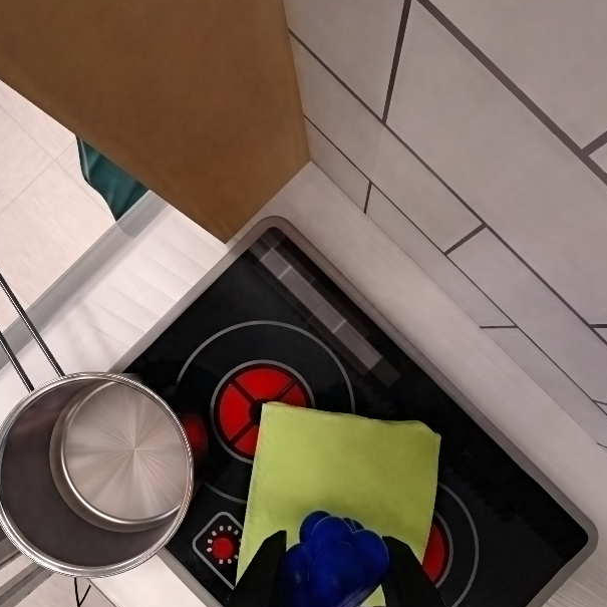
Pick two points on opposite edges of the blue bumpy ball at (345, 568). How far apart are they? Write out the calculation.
Real size ≈ 4.0 cm
Opposite edges: (281, 567), (386, 570)
Size in the image = √((386 − 281)² + (570 − 567)²) = 105 px
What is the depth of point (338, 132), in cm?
12.0
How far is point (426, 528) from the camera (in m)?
0.150
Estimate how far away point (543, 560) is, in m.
0.159
